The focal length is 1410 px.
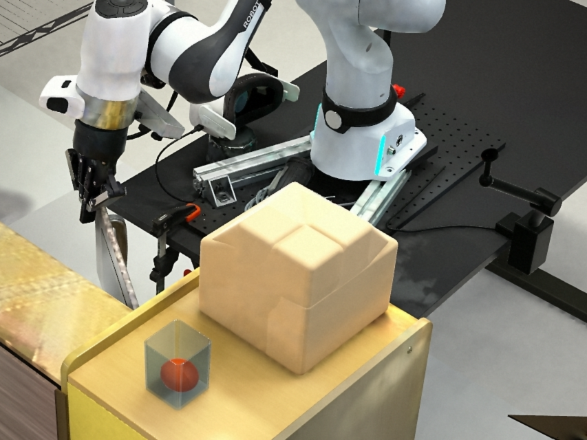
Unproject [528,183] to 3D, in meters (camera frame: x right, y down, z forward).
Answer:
(0.430, -0.066, 2.592)

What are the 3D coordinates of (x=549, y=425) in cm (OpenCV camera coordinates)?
(42.3, 34.0, 234.2)

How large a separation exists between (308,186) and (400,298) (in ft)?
1.035

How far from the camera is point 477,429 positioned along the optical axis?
3.073 meters

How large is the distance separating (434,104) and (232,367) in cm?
117.5

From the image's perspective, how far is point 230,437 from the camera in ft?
5.409

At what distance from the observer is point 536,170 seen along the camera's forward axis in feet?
8.622

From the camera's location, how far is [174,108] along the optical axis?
397.8cm

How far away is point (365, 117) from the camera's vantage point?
2.405m

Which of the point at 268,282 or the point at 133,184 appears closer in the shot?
the point at 268,282

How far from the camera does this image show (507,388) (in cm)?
317.7

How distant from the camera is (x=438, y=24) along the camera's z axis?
302.9 centimetres

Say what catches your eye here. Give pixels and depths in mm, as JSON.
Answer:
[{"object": "tan cube", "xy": [317, 288], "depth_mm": 1655}, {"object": "clear container", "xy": [178, 339], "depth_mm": 1706}]

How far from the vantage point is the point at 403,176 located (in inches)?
99.26

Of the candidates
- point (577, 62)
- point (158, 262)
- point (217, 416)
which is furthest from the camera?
point (577, 62)

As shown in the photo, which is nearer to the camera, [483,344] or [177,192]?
[177,192]

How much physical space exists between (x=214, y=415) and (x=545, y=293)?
1.858 metres

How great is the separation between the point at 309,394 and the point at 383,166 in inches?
33.41
